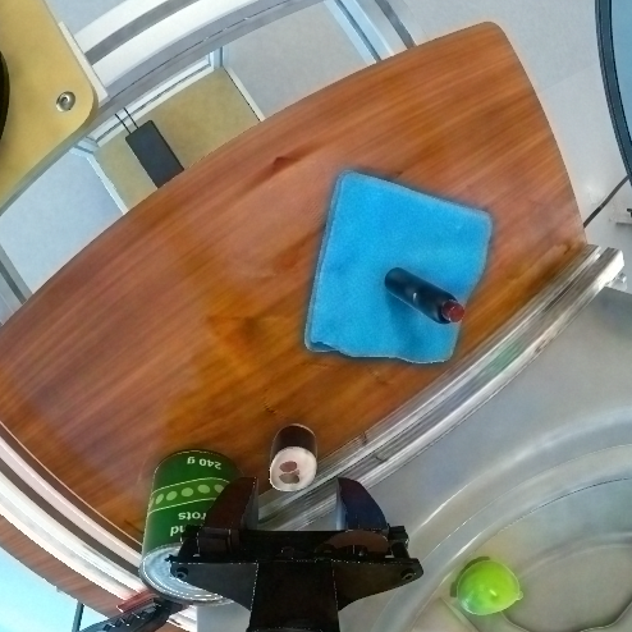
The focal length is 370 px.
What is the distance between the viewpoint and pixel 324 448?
9.66 inches

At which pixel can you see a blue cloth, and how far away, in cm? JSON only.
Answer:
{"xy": [356, 294], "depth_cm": 21.0}

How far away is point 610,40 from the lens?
0.309 feet

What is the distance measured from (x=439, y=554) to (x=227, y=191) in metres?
0.236

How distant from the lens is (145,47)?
117 millimetres

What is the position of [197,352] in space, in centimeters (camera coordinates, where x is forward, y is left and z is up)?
(20.3, 6.8, -2.1)

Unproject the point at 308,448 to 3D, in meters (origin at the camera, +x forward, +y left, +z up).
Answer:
(0.209, 0.004, -0.079)

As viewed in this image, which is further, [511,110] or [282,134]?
[511,110]

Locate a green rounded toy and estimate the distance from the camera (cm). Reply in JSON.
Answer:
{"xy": [488, 577], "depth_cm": 15.4}

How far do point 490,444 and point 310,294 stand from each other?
138mm

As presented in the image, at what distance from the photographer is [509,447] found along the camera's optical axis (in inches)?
7.04

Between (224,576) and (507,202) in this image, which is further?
(507,202)

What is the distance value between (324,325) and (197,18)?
0.174 meters

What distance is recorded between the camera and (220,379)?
8.34 inches

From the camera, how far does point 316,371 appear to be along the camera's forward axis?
0.740 ft

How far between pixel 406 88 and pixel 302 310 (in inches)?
5.85

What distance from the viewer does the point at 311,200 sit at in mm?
194

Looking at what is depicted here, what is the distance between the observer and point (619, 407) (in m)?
0.149

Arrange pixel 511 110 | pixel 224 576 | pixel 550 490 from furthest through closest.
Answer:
pixel 511 110 > pixel 550 490 > pixel 224 576
